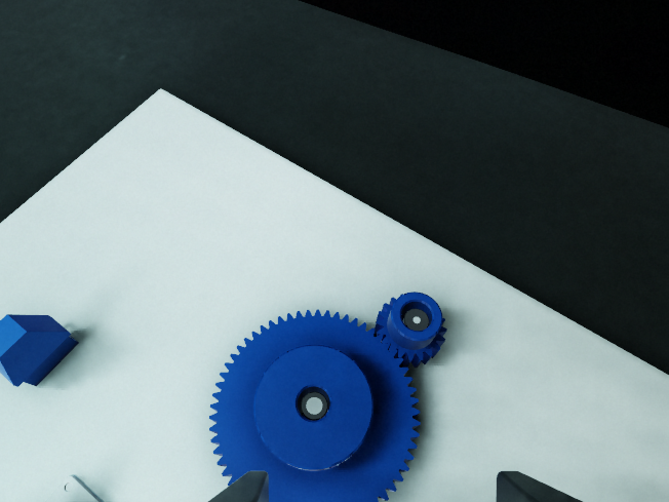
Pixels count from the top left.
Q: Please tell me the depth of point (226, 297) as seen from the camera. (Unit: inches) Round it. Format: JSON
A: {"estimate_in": 6}
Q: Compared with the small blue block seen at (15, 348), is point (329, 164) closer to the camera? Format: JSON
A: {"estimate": false}
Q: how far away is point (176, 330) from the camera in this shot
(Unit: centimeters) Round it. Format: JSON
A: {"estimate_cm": 15}
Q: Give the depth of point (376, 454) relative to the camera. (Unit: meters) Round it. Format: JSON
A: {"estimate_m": 0.13}
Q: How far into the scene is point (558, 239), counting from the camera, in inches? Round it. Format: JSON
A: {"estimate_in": 7}
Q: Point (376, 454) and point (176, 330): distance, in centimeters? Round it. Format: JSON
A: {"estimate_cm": 8}
